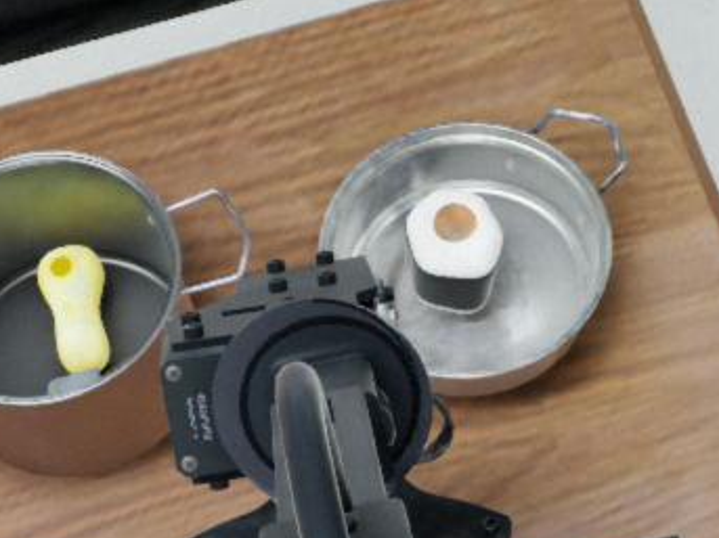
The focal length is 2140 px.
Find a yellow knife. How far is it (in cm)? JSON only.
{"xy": [68, 281], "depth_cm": 75.7}
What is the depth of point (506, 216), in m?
0.776
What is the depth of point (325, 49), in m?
0.815
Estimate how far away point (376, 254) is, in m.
0.774
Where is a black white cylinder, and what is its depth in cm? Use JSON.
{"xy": [449, 281], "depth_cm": 73.5}
